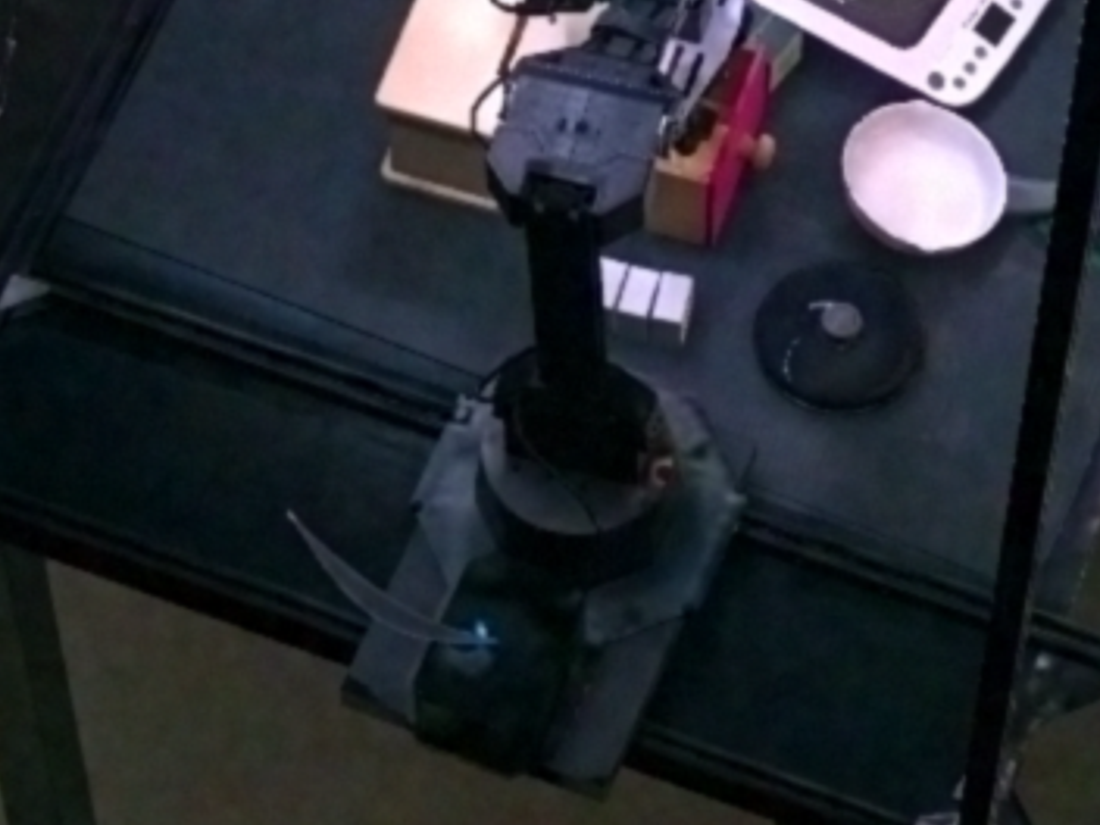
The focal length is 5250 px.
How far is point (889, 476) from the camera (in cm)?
348.9
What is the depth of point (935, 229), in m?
3.576
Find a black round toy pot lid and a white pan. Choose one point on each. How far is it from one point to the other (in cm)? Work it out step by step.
Black round toy pot lid: pixel (832, 351), depth ~ 352.0 cm
White pan: pixel (939, 157), depth ~ 360.7 cm
Gap across the image ~ 15.2 cm
Depth gap = 360.7 - 352.0 = 8.7 cm
Total distance = sqrt(gap across the image**2 + depth gap**2) = sqrt(15.2**2 + 8.7**2) = 17.5 cm
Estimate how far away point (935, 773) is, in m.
3.381
